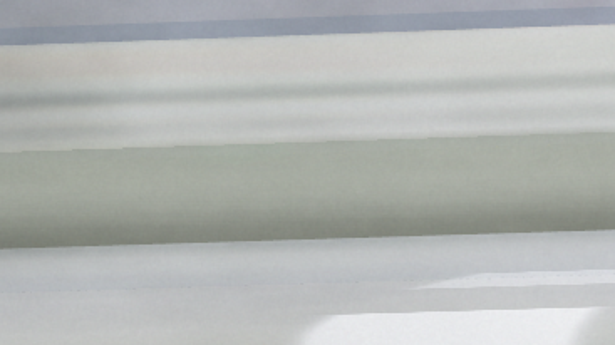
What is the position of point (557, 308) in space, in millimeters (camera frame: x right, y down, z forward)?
(37, 20, 488)

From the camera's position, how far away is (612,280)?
19.29 inches

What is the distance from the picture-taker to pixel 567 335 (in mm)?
486

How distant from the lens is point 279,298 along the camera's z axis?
1.621 feet

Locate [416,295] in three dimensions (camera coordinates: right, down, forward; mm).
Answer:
(16, 19, 492)

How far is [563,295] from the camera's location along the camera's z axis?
489 mm

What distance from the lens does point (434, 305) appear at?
0.49 m

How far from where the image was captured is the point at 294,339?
490mm

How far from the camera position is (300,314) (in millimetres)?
492

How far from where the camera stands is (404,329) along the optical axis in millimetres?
489

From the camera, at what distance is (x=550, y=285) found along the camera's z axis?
0.49 meters
